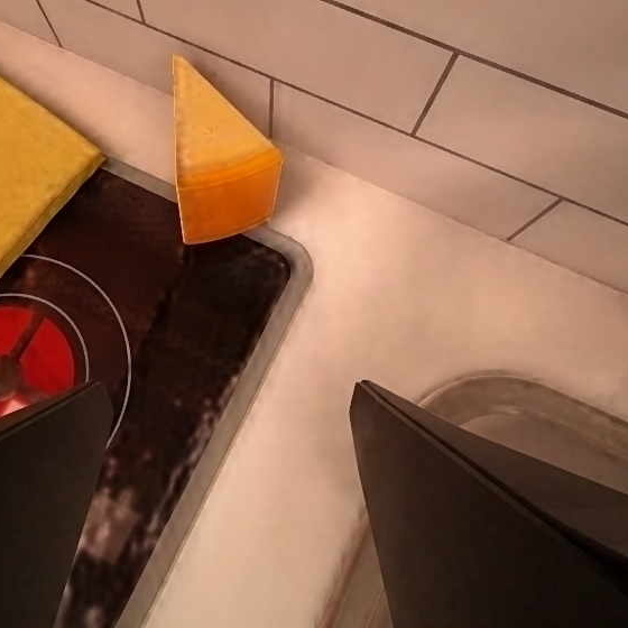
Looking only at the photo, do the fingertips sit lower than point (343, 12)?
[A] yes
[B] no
[A]
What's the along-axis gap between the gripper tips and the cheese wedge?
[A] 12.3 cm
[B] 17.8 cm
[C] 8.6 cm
[C]
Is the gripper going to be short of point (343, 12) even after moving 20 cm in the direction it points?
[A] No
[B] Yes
[A]
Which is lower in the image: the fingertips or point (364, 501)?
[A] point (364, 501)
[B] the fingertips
[A]
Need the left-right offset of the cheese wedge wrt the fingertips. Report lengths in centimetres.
Left by 0.8 cm.
